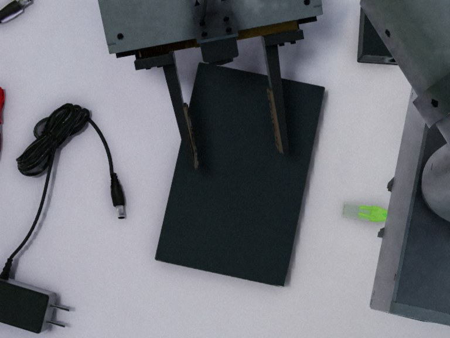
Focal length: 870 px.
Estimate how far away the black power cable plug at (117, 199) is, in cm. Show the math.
True span ≈ 3.7 cm
Edges: (114, 173), (120, 218)
Span in the image = √((120 - 114)² + (218 - 173)²) = 45 px
Distance = focal length × true span / span in the image = 870 × 3.7 / 45 = 71.5 cm
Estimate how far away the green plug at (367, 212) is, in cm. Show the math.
True span ≈ 3.1 cm
Edges: (342, 208), (382, 215)
Span in the image = √((382 - 342)² + (215 - 208)²) = 41 px
Distance = focal length × true span / span in the image = 870 × 3.1 / 41 = 65.8 cm
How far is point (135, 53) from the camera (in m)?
0.61
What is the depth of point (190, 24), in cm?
58.8
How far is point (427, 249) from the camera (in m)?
0.47
